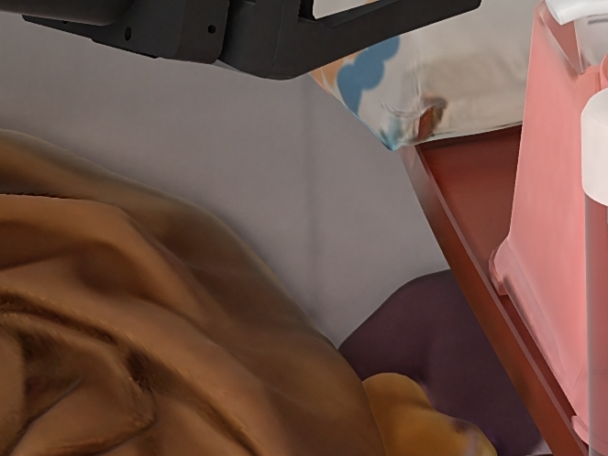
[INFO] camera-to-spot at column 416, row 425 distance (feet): 6
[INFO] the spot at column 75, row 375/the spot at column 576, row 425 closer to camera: spot at column 576, row 425
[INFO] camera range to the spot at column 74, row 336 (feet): 6
